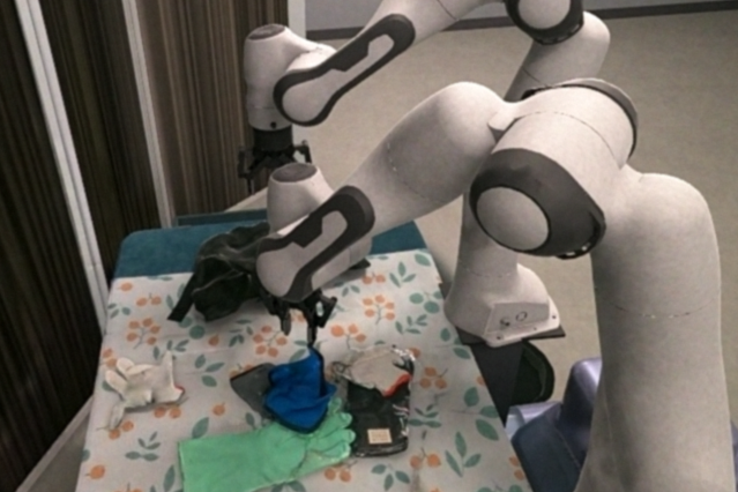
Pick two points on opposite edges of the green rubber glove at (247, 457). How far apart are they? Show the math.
Real span ≈ 27.8 cm
Opposite edges: (181, 476), (350, 429)
Span in pixels = √((350 − 181)² + (476 − 429)²) = 175 px
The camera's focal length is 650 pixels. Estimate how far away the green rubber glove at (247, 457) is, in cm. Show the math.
Depth = focal length × real span ÷ span in pixels = 650 × 27.8 ÷ 175 = 103.3 cm
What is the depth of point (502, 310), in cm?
123.2
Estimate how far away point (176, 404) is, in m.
1.15
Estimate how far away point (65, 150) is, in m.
1.64
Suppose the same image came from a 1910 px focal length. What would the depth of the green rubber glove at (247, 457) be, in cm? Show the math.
Depth = focal length × real span ÷ span in pixels = 1910 × 27.8 ÷ 175 = 303.4 cm
